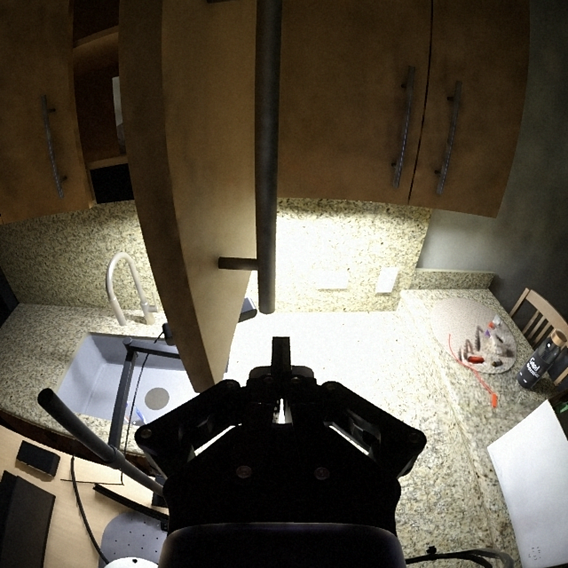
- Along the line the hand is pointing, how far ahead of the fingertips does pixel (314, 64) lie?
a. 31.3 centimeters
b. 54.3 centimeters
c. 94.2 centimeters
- a
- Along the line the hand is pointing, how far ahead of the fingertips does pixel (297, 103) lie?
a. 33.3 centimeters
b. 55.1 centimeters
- a
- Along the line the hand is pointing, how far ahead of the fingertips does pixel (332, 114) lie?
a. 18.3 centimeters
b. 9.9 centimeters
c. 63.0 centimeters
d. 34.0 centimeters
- d
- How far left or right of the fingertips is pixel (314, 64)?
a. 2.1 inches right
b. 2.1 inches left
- a
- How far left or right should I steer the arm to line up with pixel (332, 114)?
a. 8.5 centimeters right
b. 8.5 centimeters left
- a
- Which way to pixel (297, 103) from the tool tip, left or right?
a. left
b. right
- b
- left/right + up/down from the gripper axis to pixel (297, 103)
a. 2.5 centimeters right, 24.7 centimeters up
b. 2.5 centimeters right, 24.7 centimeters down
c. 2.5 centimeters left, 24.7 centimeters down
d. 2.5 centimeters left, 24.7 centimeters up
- a
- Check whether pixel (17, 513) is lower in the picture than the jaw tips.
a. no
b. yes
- b
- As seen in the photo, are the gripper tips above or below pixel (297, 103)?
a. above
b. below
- b
